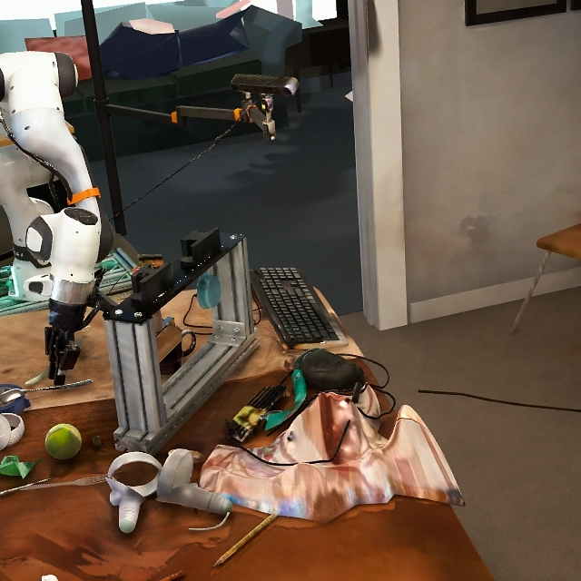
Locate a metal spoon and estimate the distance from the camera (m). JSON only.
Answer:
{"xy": [4, 395], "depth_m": 2.030}

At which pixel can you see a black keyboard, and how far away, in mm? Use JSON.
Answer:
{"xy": [292, 323], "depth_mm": 2263}

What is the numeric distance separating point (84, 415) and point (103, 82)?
1220 mm

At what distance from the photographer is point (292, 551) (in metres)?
1.585

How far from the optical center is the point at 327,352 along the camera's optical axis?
208.1cm

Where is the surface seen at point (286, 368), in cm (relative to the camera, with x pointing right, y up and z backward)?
(-0.9, -16.3, -213.0)

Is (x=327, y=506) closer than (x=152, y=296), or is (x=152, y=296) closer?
(x=327, y=506)

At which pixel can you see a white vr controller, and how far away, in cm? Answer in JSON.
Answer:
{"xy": [133, 497], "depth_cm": 168.6}

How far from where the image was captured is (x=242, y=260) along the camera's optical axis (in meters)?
2.111

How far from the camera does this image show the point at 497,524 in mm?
2804

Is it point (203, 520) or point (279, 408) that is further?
point (279, 408)

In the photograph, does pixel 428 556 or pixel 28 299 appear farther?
pixel 28 299

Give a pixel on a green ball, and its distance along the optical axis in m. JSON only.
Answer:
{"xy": [62, 438], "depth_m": 1.831}

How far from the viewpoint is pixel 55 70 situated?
86.09 inches

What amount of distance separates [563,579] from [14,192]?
167.1 centimetres

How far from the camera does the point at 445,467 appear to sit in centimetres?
172.5

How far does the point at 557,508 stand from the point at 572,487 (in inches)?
4.45

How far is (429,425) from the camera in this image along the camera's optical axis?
3296 millimetres

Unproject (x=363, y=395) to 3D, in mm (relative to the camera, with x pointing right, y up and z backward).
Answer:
(143, -205, -1984)

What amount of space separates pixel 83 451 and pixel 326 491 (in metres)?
0.489

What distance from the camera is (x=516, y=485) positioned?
296.2 centimetres
